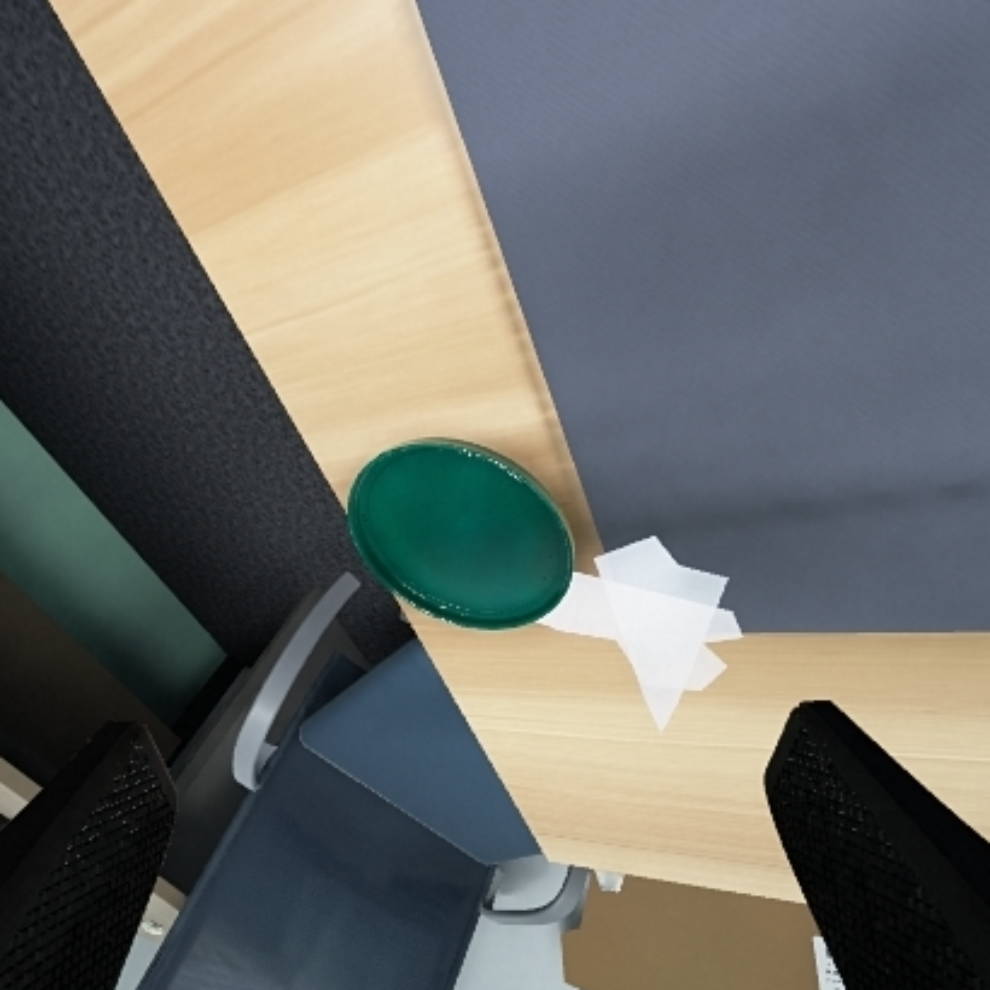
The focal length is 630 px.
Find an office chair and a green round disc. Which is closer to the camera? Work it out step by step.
Office chair: at (245, 971), depth ≈ 94.2 cm
Green round disc: at (515, 566), depth ≈ 23.6 cm
Comparison: 23.6 < 94.2
Answer: green round disc
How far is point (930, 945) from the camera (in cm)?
7.1
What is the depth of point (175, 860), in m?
1.16
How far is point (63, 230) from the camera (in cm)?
108.6
